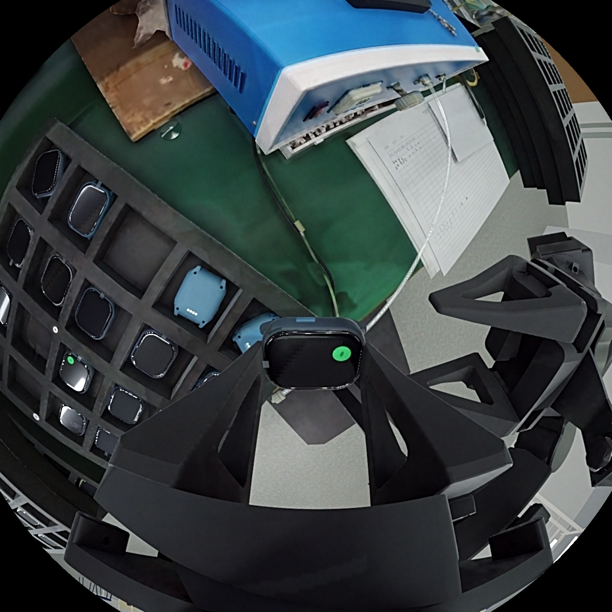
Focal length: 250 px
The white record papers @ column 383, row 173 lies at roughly 24.6cm from the camera.
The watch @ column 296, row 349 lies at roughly 10.2cm from the camera.
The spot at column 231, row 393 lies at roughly 6.5cm from the camera.
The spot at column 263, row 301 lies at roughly 20.5cm from the camera.
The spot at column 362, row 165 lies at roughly 23.8cm from the camera.
